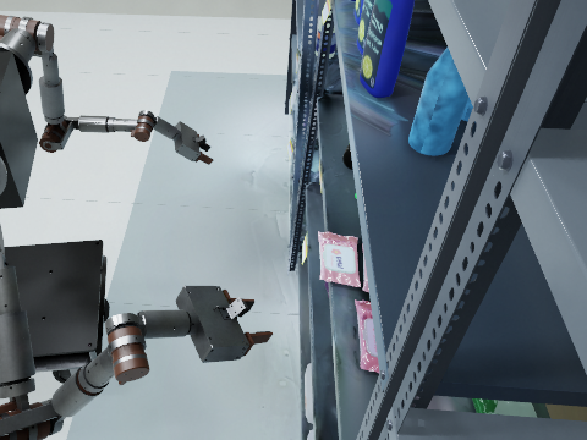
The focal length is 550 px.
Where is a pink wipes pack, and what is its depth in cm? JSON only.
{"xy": [344, 271], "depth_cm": 123.9}
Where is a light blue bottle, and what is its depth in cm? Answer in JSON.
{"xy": [448, 84], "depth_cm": 85.5}
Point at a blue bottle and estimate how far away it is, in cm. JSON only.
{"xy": [385, 55], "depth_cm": 100.8}
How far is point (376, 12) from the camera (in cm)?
100.6
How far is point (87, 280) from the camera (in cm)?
190.4
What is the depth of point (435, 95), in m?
0.875
